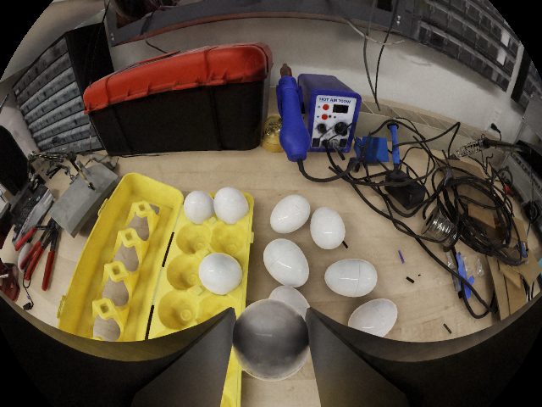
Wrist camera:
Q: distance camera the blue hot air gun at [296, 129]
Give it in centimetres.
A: Approximately 32.0 cm.
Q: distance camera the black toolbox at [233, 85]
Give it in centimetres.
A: Approximately 31.3 cm.
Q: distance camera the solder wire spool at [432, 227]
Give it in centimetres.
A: Approximately 24.4 cm.
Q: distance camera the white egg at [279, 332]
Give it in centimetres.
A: Approximately 8.0 cm.
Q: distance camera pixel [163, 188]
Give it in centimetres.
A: Approximately 28.2 cm.
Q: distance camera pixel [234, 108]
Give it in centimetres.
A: Approximately 34.8 cm.
